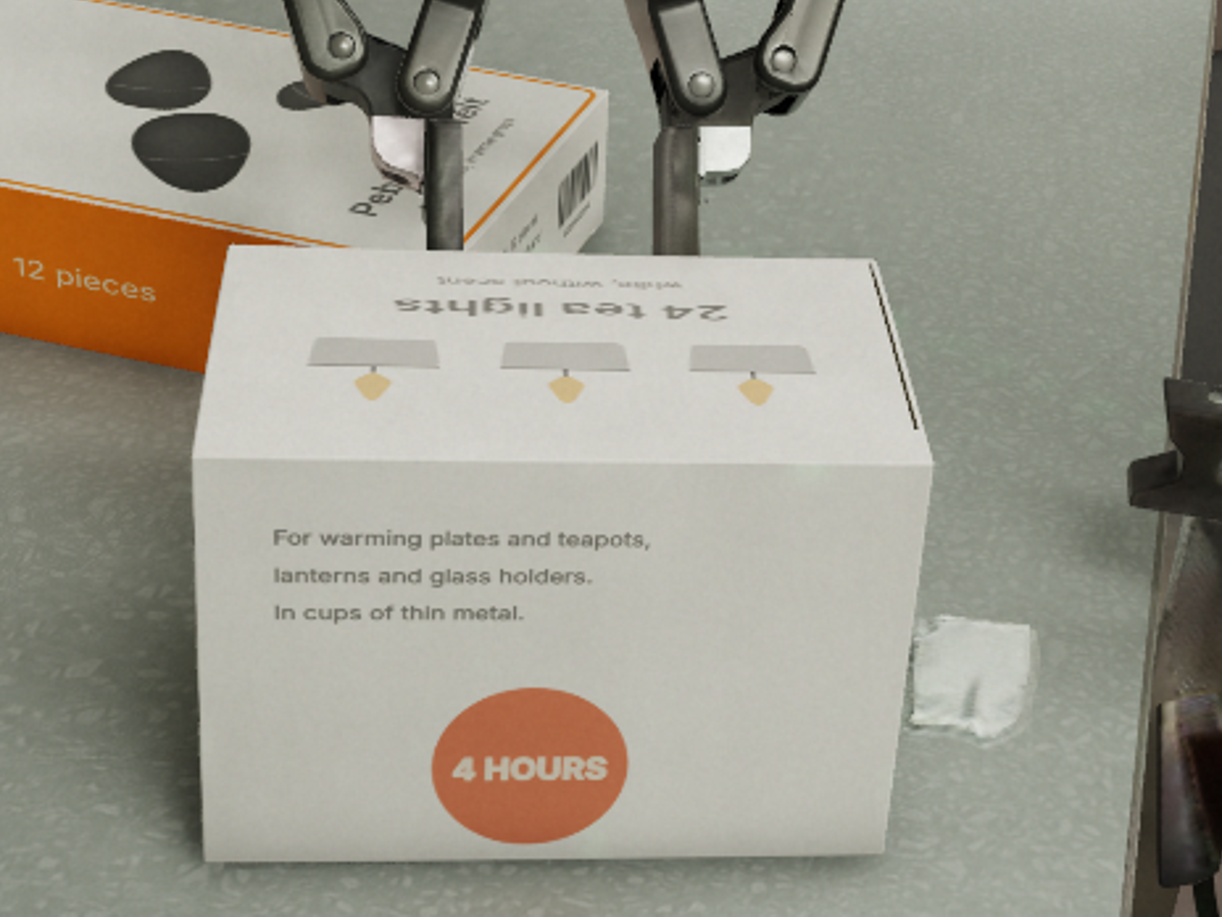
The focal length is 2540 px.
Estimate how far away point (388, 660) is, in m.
0.46
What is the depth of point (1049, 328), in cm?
70.6
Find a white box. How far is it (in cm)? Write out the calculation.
Pixel: (575, 612)
Opposite edges: (195, 554), (921, 547)
Size in pixels = sqrt((921 - 195)^2 + (554 - 547)^2) = 726 px
Physical size ≈ 13.0 cm
Distance from the camera = focal length * physical size / size in pixels = 2540 * 13.0 / 726 = 45.5 cm
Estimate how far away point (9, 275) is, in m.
0.65
